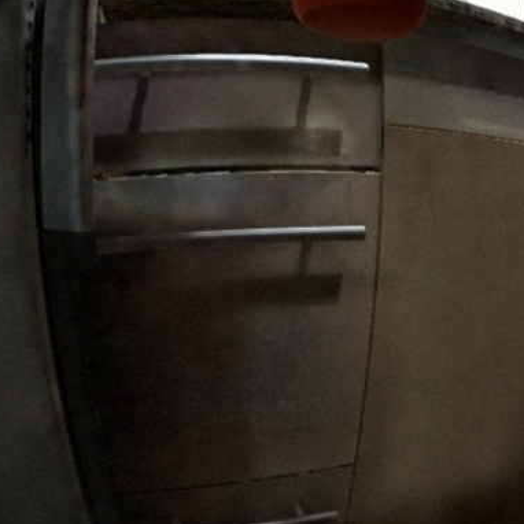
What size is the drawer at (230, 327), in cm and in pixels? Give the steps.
True size ≈ 24.8 cm
Endpoints: (86, 337), (371, 318)
Size in the image = √((371 - 86)² + (337 - 318)²) = 286 px
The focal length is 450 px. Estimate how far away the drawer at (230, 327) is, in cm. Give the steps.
Depth = focal length · true size / size in the image = 450 · 24.8 / 286 = 39.0 cm
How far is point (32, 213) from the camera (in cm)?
24.1
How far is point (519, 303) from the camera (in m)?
0.420
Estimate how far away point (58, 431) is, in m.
0.276
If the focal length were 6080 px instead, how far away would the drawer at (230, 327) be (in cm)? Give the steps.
Depth = focal length · true size / size in the image = 6080 · 24.8 / 286 = 527.2 cm
